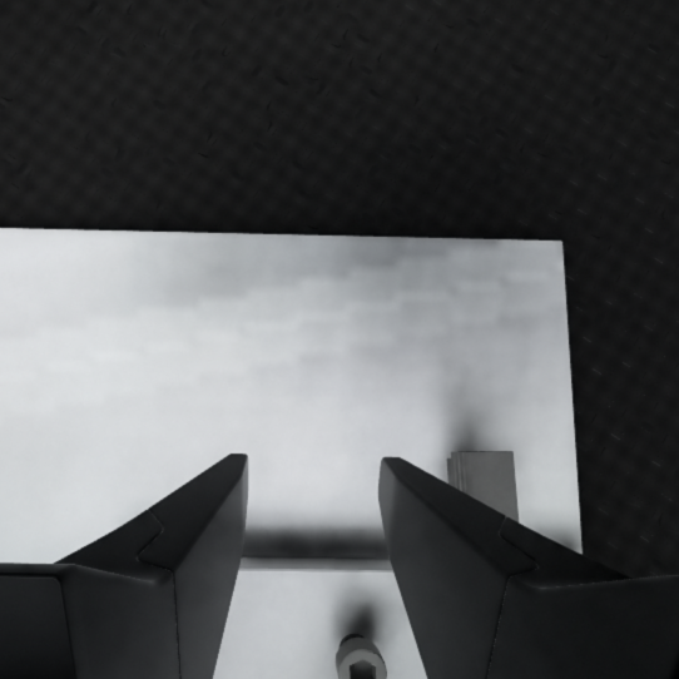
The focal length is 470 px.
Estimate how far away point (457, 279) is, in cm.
16.8
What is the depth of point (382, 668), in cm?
12.3
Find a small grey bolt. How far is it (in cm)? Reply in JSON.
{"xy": [362, 657], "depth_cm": 12.4}
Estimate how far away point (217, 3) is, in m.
0.187
